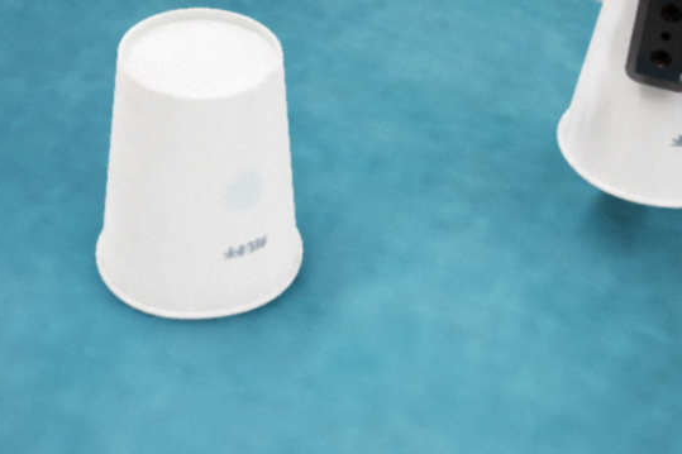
Hey, how wide's the white paper cup @ <205, 209>?
(1) 38 mm
(2) 60 mm
=> (2) 60 mm
Check the length of the white paper cup @ <205, 209>.
(1) 66 mm
(2) 103 mm
(3) 160 mm
=> (2) 103 mm
What distance is the white paper cup @ <205, 209> from the camera at?
(1) 469 mm
(2) 770 mm
=> (1) 469 mm
